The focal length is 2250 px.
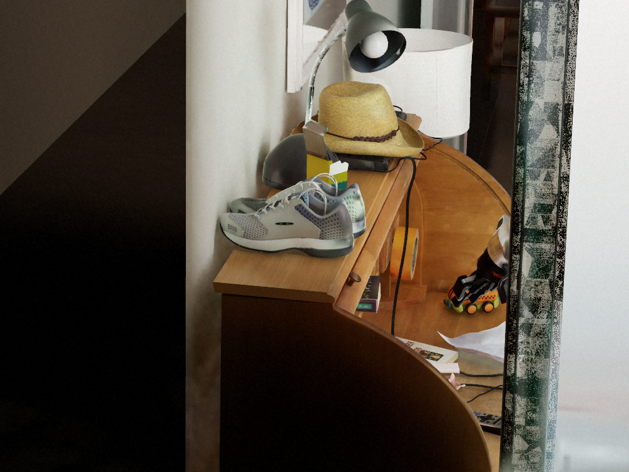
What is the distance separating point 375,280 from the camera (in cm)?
483.0

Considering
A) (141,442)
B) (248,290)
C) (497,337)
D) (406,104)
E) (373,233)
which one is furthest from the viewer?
(141,442)

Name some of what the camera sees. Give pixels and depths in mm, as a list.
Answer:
- dark grey desk lamp (372, 37): 4491 mm
- black cable (394, 309): 4973 mm
- sneaker (306, 234): 4260 mm
- straw hat (347, 123): 4868 mm

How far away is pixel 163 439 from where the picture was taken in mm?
6306

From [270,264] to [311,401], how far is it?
271 mm

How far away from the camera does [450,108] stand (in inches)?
215.06

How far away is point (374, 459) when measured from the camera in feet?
13.700

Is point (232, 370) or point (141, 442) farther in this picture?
point (141, 442)

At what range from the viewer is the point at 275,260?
424.6 centimetres

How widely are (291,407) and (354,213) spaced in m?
0.422

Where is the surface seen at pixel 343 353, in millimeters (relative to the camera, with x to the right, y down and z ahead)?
(54, 215, 4120)

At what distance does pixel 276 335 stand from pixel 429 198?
122.7 centimetres

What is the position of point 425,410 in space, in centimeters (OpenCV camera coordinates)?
(20.3, 32.0, 412.8)

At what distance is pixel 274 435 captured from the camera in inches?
165.21

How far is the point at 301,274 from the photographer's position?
4171mm

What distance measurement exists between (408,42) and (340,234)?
5.052ft

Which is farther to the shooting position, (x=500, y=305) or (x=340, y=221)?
(x=500, y=305)

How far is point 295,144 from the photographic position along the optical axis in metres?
4.677
